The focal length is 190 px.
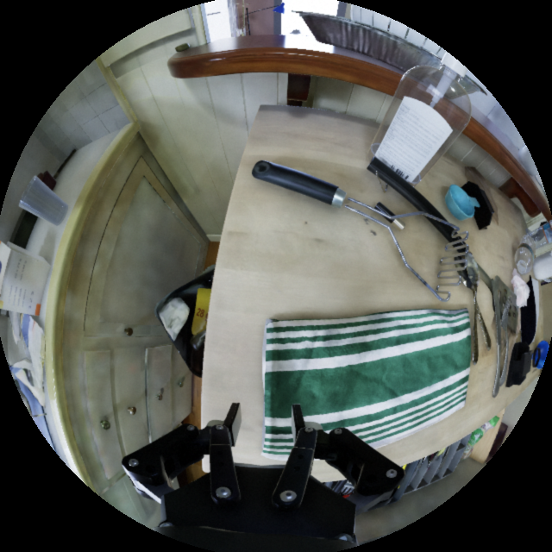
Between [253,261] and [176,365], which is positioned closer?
[253,261]

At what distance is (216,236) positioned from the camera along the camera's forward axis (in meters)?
1.138

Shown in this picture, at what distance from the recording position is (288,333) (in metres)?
0.192

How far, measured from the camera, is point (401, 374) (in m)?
0.179

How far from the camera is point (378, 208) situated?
0.742 ft

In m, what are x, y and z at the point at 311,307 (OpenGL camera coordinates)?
(0.039, -0.034, -0.206)

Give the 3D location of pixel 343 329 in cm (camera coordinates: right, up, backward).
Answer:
(7.2, -5.7, -19.3)

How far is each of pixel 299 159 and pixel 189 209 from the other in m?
0.772

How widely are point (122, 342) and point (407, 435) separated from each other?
730 mm

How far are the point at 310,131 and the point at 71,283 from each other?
0.602 meters

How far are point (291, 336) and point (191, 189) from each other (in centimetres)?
75.8

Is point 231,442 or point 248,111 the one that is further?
point 248,111

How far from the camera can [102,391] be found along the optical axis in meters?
0.325

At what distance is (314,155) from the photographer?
26.2cm

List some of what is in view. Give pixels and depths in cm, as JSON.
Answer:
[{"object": "clear plastic container", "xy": [424, 122], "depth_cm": 12.9}, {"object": "potato masher", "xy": [311, 184], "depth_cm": 21.4}, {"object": "kitchen drawer", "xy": [93, 364], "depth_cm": 31.7}, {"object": "cupboard door", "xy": [95, 291], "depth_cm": 35.3}]

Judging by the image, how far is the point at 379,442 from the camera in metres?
0.156

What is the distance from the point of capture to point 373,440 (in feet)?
0.518

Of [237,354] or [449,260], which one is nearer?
[237,354]
